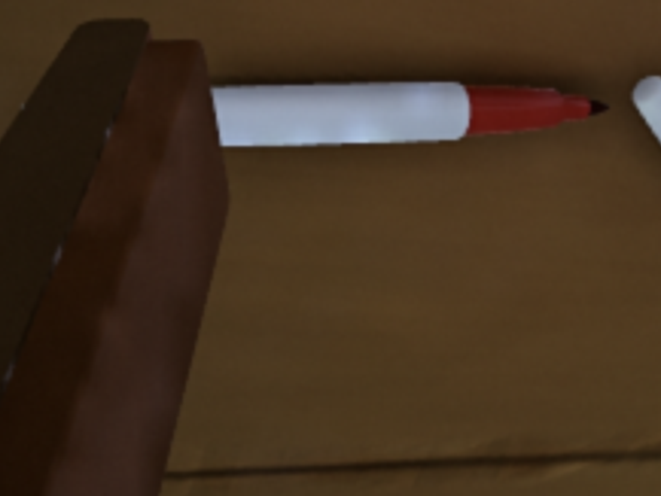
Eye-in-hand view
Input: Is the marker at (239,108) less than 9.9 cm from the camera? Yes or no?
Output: No
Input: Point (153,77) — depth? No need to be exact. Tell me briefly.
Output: Estimated at 6 cm.
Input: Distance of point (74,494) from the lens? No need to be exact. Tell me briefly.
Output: Depth: 4 cm.
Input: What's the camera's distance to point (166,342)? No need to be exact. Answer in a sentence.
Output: It's about 6 cm away.
